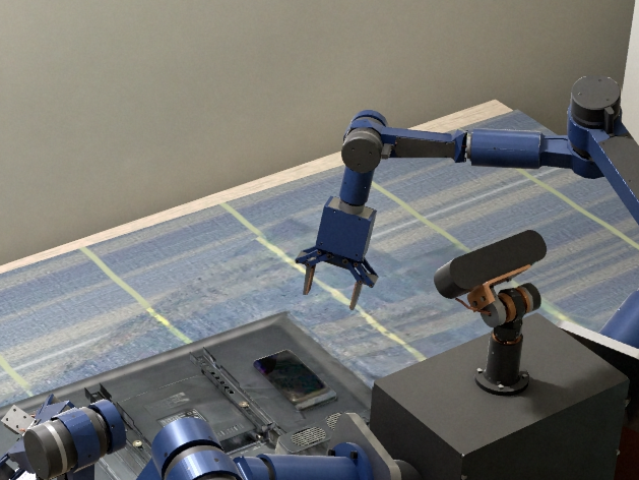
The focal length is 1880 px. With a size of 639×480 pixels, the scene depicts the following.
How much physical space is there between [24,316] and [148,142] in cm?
45.9

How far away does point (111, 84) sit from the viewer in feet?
11.796

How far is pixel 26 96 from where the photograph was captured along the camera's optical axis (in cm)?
348.7

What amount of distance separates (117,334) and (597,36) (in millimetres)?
1547

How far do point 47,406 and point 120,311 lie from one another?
1102mm

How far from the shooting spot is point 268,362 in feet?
10.816

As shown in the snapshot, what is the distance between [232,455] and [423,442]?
75.5 centimetres

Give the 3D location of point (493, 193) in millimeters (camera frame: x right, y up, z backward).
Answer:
(362, 96, -3925)

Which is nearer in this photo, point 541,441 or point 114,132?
point 541,441

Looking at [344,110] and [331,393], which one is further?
[344,110]

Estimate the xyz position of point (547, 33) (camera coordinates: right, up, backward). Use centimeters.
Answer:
(51.9, 47.2, -429.6)

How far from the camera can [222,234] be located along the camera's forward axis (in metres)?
3.749

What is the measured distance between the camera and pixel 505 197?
391.3 cm

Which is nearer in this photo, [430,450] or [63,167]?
[430,450]

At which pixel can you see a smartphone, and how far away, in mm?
[295, 377], 3263 mm

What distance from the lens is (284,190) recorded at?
3.900 meters

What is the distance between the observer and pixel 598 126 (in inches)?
111.06

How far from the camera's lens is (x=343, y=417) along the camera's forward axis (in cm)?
243.2
